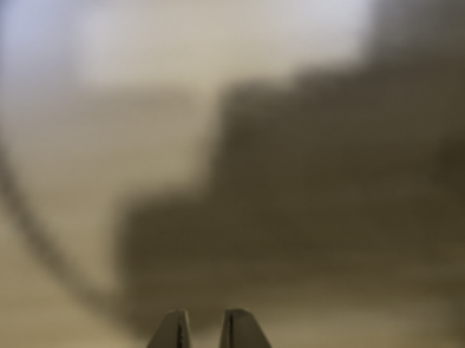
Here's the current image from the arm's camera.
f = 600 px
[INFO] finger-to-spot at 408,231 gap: 0.092 metres
